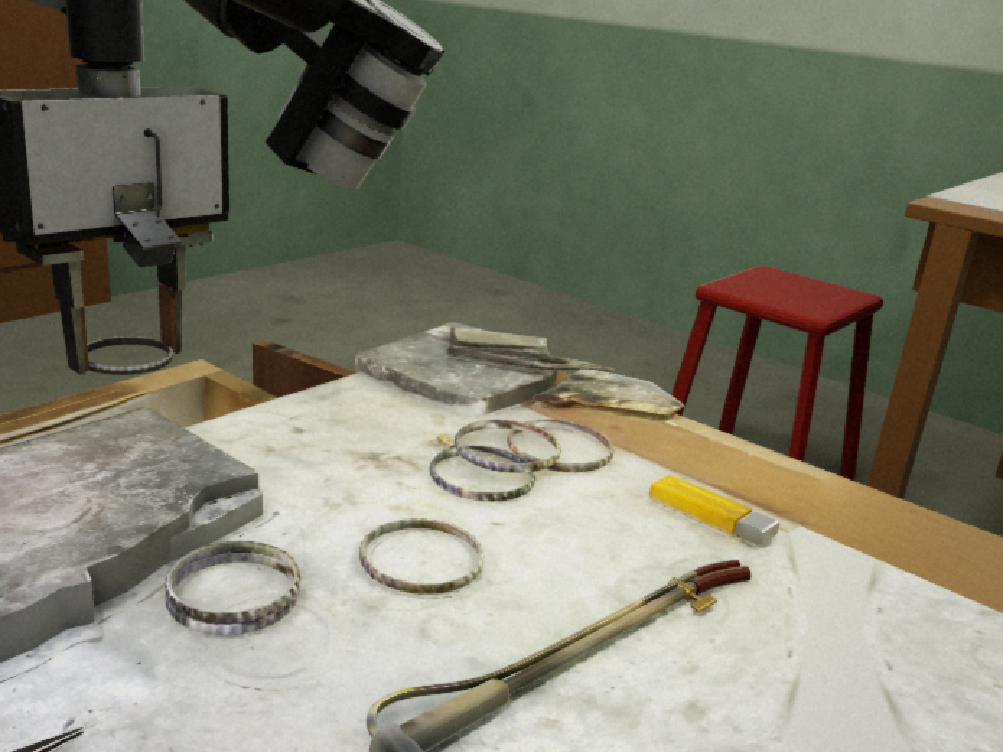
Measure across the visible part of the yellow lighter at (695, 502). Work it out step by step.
Actual size ≈ 7.5 cm
Edges: (651, 484), (775, 535)
Apparent size = sqrt((775 - 651)^2 + (535 - 484)^2) = 134 px
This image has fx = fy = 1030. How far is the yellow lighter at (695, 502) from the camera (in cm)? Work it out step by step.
Distance from the camera = focal length * actual size / apparent size = 1030 * 7.5 / 134 = 57.6 cm
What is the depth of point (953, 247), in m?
1.477
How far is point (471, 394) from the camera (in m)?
0.694
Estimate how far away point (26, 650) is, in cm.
43.7
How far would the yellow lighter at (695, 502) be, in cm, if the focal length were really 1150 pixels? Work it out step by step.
Distance from the camera = focal length * actual size / apparent size = 1150 * 7.5 / 134 = 64.4 cm
